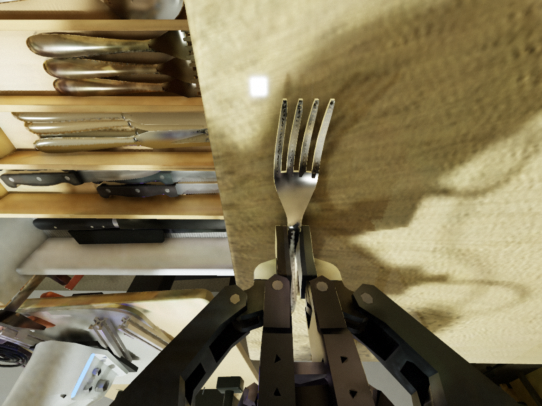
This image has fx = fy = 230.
- Range to the table knife at <163, 138>?
[A] 25.0 cm [B] 38.2 cm
- [A] 25.0 cm
- How much farther from the camera is the blade guard at <156, 234> than pixel <127, 27>?
[A] 19.0 cm [B] 10.3 cm
- [A] 19.0 cm
- how far away is pixel <393, 260> from the camera in this shot
[A] 17.2 cm [B] 35.4 cm
- [A] 17.2 cm
- What's the depth to the fork at <291, 197>?
[A] 20.9 cm [B] 56.2 cm [C] 12.8 cm [D] 34.3 cm
- [C] 12.8 cm
- What's the camera depth reading for pixel <83, 310>?
[A] 46.6 cm [B] 95.2 cm
- [A] 46.6 cm
- How far back from the lens is the steak knife at <116, 188>?
[A] 14.3 cm [B] 6.8 cm [C] 29.8 cm
- [C] 29.8 cm
- distance camera pixel <527, 278>
[A] 18.3 cm [B] 10.2 cm [C] 5.7 cm [D] 3.2 cm
- [A] 18.3 cm
- What distance is pixel <36, 324> from the camera at?
[A] 70.1 cm [B] 48.6 cm
- [B] 48.6 cm
